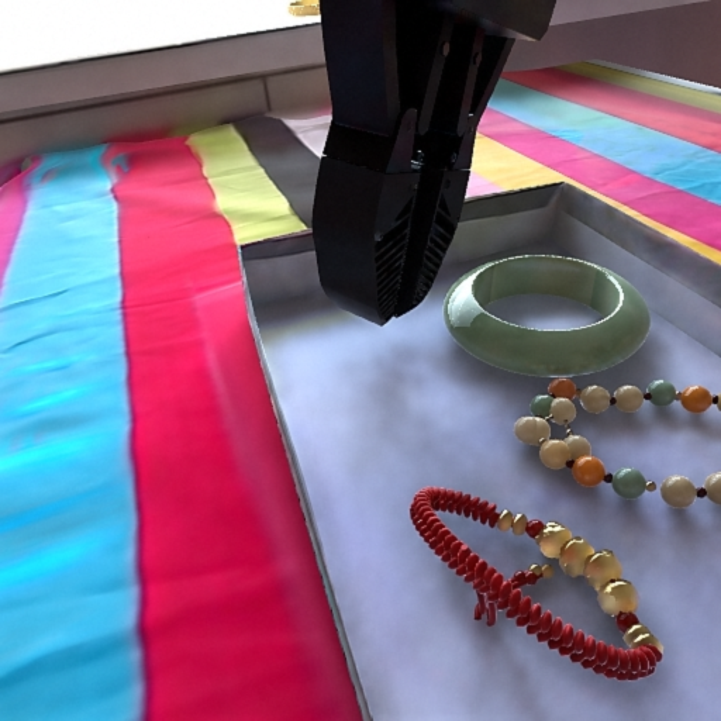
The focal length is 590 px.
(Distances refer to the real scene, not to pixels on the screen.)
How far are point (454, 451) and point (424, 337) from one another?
0.230 ft

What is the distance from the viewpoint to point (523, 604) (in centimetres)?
13.1

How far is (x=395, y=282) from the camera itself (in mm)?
224

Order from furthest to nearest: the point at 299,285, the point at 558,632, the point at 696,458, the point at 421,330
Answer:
the point at 299,285 → the point at 421,330 → the point at 696,458 → the point at 558,632

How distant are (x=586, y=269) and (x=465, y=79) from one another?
3.97 inches

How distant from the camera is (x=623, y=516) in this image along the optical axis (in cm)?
17.8

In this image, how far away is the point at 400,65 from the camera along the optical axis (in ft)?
0.630

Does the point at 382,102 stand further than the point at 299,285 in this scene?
No

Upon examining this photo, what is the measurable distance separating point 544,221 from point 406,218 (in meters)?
0.137

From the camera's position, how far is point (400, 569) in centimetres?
17.0

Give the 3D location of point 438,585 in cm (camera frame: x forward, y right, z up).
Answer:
(16.5, 2.2, -6.3)

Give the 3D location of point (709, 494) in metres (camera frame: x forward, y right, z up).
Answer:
(0.175, 0.103, -0.040)

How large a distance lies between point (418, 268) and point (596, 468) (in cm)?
10.1

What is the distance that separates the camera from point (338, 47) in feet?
0.580

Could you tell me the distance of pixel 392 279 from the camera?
22.1cm

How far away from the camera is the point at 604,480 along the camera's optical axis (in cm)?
18.3

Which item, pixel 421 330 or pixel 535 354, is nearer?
pixel 535 354
